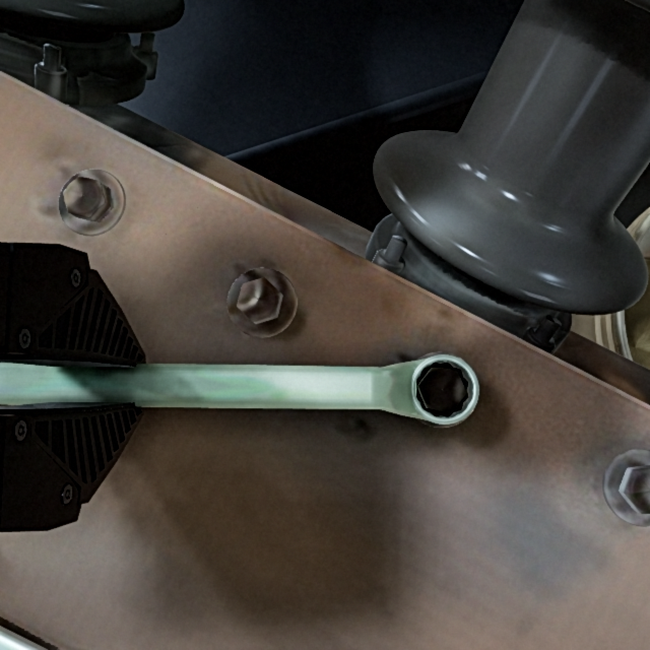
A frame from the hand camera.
Q: which of the flange bolt located at <89, 191> and the point at <48, 412> does the camera see from farther away
A: the flange bolt located at <89, 191>
Q: At what distance from the camera does the point at <350, 190> appear?
A: 75.8 centimeters
Q: Is the point at <19, 48> or is the point at <411, 194> the farther one from the camera?
A: the point at <19, 48>
Q: does the point at <231, 368> sit further than 8.8 centimeters away from the lens
A: yes
Q: which of the point at <57, 394> and the point at <455, 253> does the camera see from farther away
A: the point at <455, 253>
Q: Can you estimate how far the flange bolt located at <89, 191> is from the point at <48, 412>?
A: 10.1 centimeters
